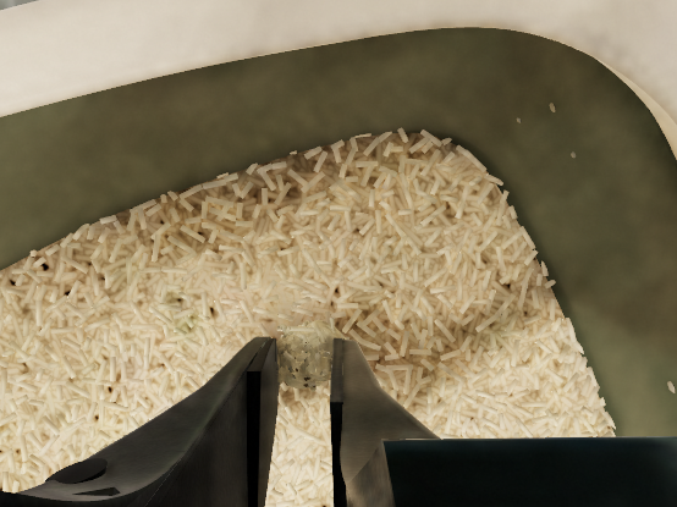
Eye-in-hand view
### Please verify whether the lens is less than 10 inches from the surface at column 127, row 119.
yes

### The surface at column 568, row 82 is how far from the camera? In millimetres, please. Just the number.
119

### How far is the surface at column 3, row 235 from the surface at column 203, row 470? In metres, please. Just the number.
0.101

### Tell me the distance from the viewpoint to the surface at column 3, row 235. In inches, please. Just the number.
6.0

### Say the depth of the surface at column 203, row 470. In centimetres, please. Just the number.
8.5

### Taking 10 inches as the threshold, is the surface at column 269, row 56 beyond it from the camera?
no

